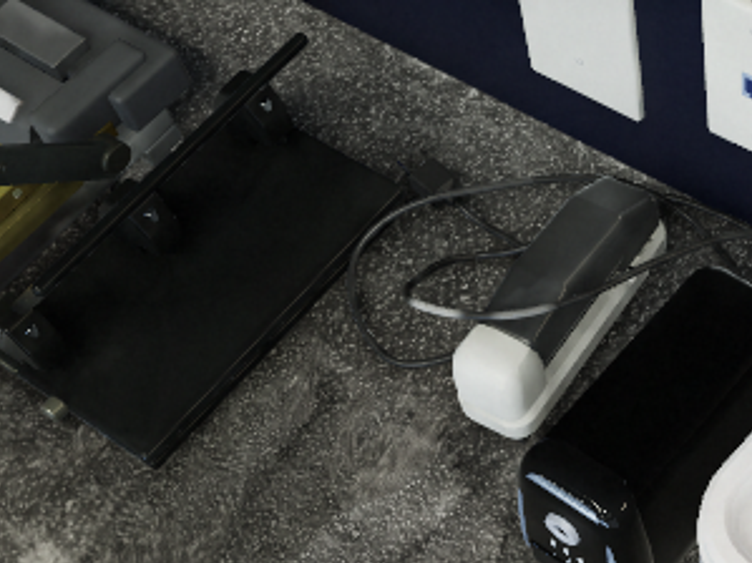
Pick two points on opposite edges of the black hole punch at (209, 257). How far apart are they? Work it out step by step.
Actual size ≈ 24.5 cm
Endpoints: (46, 414), (327, 145)
Apparent size = √((327 - 46)² + (414 - 145)²) = 389 px
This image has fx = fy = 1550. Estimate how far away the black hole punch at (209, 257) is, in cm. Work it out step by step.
Depth = focal length × actual size / apparent size = 1550 × 24.5 / 389 = 97.6 cm
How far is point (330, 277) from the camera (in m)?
0.96
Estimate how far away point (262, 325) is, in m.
0.93
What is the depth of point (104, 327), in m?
0.94
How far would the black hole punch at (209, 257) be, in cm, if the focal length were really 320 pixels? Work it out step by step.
Depth = focal length × actual size / apparent size = 320 × 24.5 / 389 = 20.2 cm
